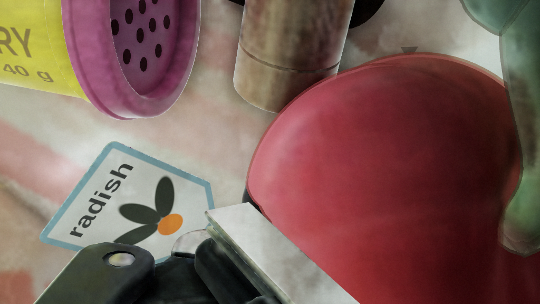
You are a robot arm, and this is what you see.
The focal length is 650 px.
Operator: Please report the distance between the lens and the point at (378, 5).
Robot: 0.155 m
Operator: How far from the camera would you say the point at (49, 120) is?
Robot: 0.200 m
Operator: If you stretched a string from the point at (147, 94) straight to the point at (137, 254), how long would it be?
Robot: 0.049 m
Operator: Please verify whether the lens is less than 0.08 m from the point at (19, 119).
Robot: No
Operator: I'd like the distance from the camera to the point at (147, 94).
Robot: 0.151 m
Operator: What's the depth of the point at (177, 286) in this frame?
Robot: 0.115 m
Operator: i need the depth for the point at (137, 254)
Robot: 0.114 m
